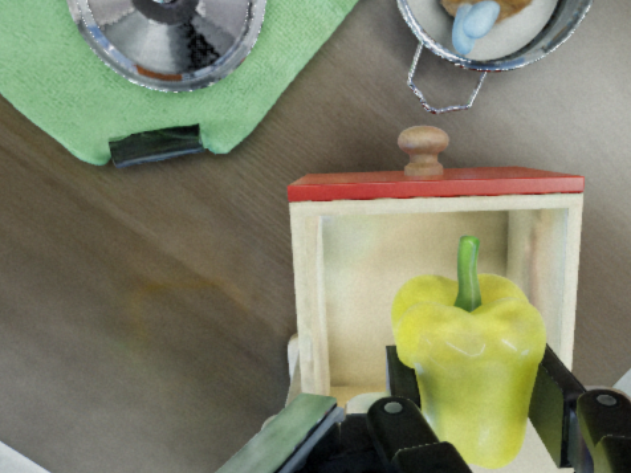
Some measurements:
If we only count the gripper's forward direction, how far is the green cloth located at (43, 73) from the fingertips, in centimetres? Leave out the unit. 14.3
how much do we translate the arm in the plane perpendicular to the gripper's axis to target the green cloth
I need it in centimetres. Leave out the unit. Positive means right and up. -19.4, +10.1
